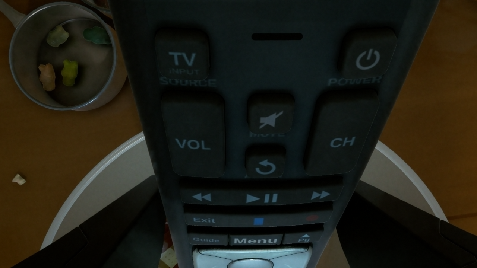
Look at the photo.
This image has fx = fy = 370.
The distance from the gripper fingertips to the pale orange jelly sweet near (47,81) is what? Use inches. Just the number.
6.9
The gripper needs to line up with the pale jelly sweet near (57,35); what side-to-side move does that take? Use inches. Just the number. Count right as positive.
-4.1
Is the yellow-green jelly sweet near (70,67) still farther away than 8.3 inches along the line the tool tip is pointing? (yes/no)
no
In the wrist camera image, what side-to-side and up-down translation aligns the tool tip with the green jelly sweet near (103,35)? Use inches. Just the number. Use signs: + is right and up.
-3.0, 1.1
